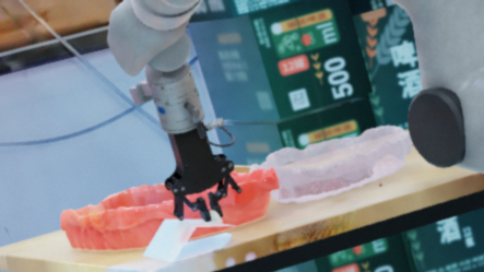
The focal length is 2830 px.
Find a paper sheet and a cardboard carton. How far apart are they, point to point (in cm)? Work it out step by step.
Paper sheet: at (168, 238), depth ≈ 368.2 cm
Cardboard carton: at (282, 45), depth ≈ 519.6 cm
Difference across the image ≈ 41.2 cm
Depth difference = 519.6 - 368.2 = 151.4 cm
Total distance = √(difference across the image² + depth difference²) = √(41.2² + 151.4²) = 156.9 cm
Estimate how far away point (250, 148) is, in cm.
534.3
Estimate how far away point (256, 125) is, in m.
5.29
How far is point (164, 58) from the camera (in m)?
3.52
